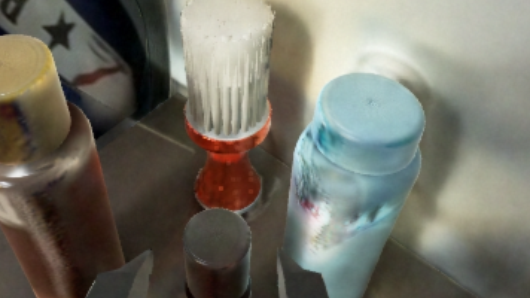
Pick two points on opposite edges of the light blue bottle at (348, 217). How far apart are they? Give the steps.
Actual span ≈ 5.5 cm
Endpoints: (288, 190), (388, 236)
Span in pixels = √((388 - 288)² + (236 - 190)²) = 110 px
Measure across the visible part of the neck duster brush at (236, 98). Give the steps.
Actual span ≈ 4.7 cm
Endpoints: (187, 97), (267, 100)
Span in pixels = √((267 - 187)² + (100 - 97)²) = 80 px
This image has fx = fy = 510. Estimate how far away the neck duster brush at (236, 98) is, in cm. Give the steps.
Distance from the camera = focal length · actual span / span in pixels = 510 · 4.7 / 80 = 30.0 cm
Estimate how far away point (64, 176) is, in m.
0.219
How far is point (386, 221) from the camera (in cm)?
24.1
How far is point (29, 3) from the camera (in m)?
0.309
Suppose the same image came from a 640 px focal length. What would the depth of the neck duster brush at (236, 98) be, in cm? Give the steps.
Distance from the camera = focal length · actual span / span in pixels = 640 · 4.7 / 80 = 37.6 cm
